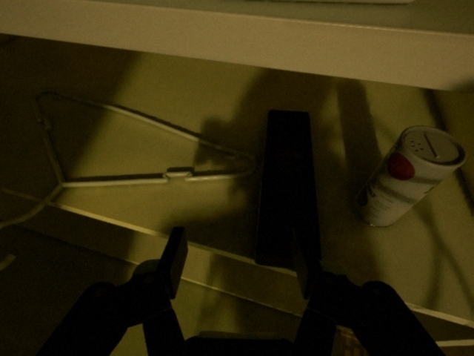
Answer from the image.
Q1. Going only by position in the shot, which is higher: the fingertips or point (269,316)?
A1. In the shot, the fingertips appear higher than point (269,316).

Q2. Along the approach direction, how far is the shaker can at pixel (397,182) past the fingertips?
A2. 29 millimetres or so.

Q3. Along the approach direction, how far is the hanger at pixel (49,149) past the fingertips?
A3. 143 millimetres or so.

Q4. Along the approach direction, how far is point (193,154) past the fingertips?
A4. 139 millimetres or so.

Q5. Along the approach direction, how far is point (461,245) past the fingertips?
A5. 35 millimetres or so.

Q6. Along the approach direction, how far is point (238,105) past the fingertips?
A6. 225 millimetres or so.

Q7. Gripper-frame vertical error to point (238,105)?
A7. You'd move 49 millimetres up.

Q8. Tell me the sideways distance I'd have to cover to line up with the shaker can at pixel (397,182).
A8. Roughly 119 millimetres right.

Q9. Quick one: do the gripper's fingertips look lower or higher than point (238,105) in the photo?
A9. In the photo, the gripper's fingertips appear lower than point (238,105).

